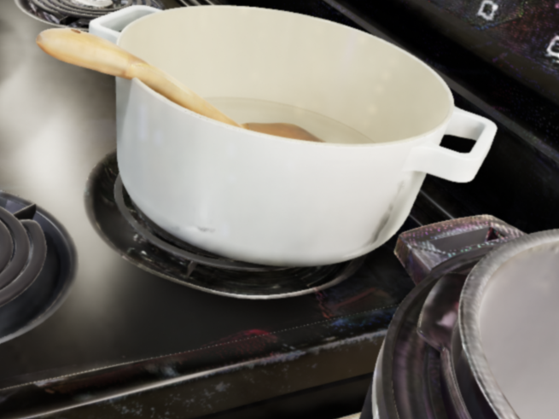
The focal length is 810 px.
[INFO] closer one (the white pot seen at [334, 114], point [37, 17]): the white pot seen at [334, 114]
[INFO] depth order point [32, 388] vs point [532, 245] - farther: point [32, 388]
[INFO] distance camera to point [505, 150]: 25.8 inches
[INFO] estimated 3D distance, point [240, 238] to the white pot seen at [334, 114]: 8.7 inches
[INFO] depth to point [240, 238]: 20.8 inches
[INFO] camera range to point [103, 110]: 28.6 inches
